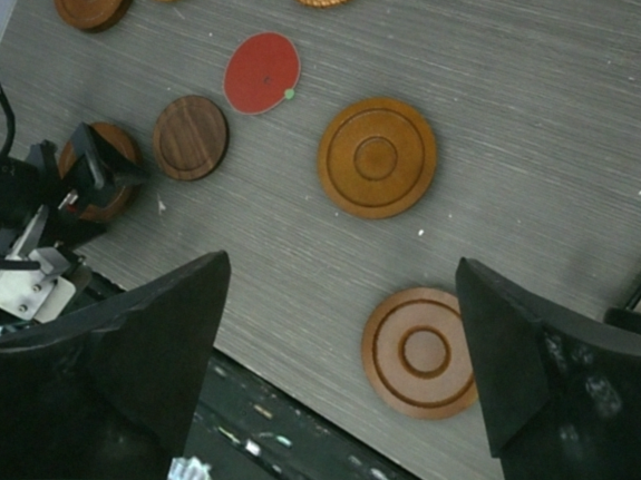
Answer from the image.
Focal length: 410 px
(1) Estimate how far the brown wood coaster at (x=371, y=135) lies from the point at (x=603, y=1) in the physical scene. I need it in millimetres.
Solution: Taking depth into account, the point at (x=603, y=1) and the brown wood coaster at (x=371, y=135) are 216 millimetres apart.
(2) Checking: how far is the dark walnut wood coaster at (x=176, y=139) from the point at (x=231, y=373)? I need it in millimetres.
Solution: As the crow flies, the dark walnut wood coaster at (x=176, y=139) to the point at (x=231, y=373) is 246 millimetres.
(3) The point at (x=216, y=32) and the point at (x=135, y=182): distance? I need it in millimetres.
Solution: The 3D distance between the point at (x=216, y=32) and the point at (x=135, y=182) comes to 177 millimetres.
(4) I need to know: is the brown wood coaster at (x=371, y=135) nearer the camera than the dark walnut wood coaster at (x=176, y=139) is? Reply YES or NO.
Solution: YES.
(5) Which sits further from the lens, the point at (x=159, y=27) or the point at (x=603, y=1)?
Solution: Of the point at (x=603, y=1) and the point at (x=159, y=27), the more remote from the camera is the point at (x=159, y=27).
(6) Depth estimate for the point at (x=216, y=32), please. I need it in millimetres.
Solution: The distance between the lens and the point at (x=216, y=32) is 442 millimetres.
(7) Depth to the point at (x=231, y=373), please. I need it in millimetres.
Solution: The estimated depth of the point at (x=231, y=373) from the camera is 415 millimetres.
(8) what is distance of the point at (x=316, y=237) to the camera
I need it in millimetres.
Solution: The distance between the lens and the point at (x=316, y=237) is 391 millimetres.
